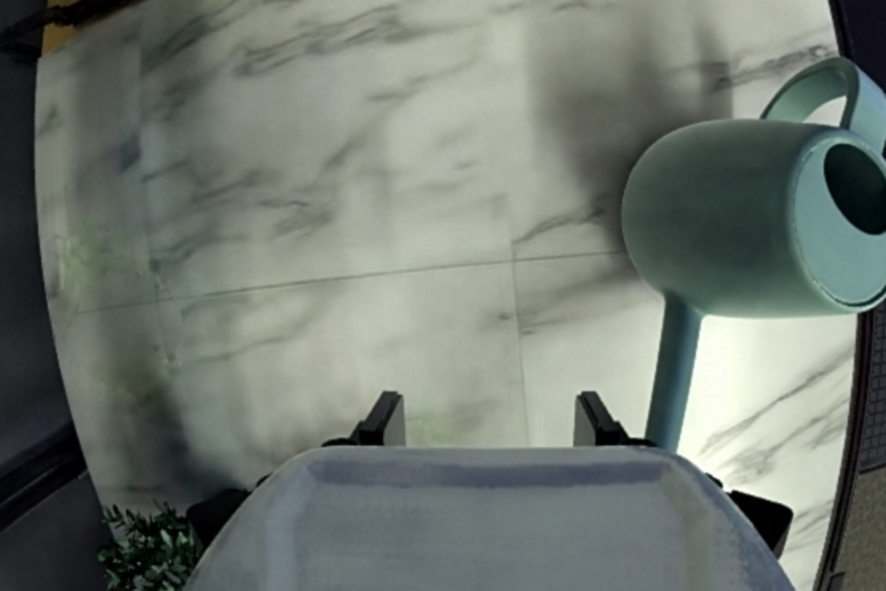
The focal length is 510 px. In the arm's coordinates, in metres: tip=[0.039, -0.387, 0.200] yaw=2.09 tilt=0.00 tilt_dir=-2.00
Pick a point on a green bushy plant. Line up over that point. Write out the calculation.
Green bushy plant: pixel (165, 577)
Where the gripper would land: (490, 325)
Gap right in the image ≈ -0.217 m
Gap up in the image ≈ -0.144 m
Image right, in the arm's axes = (cos(yaw), sin(yaw)) = (cos(2.09), sin(2.09)) = (-0.496, 0.868)
Image up, in the arm's axes = (-sin(yaw), cos(yaw)) = (-0.868, -0.496)
Move = gap right · image right + gap up · image up = -0.217 · (-0.496, 0.868) + (-0.144) · (-0.868, -0.496) = (0.233, -0.117) m
Target = tip + move = (0.039, -0.387) + (0.233, -0.117) = (0.272, -0.504) m
Distance to move = √(0.233² + (-0.117)²) = 0.261 m
Lined up already (within 0.02 m)? 0.261 ≥ 0.02, so no
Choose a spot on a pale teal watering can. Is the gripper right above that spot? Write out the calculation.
Pale teal watering can: pixel (717, 210)
Where the gripper would land: (490, 325)
Gap right in the image ≈ 0.110 m
Gap up in the image ≈ 0.086 m
Image right, in the arm's axes = (cos(yaw), sin(yaw)) = (cos(2.09), sin(2.09)) = (-0.496, 0.868)
Image up, in the arm's axes = (-sin(yaw), cos(yaw)) = (-0.868, -0.496)
Move = gap right · image right + gap up · image up = 0.110 · (-0.496, 0.868) + 0.086 · (-0.868, -0.496) = (-0.129, 0.053) m
Target = tip + move = (0.039, -0.387) + (-0.129, 0.053) = (-0.090, -0.334) m
Distance to move = √((-0.129)² + 0.053²) = 0.139 m
Lined up (within 0.02 m)? 0.139 ≥ 0.02, so no
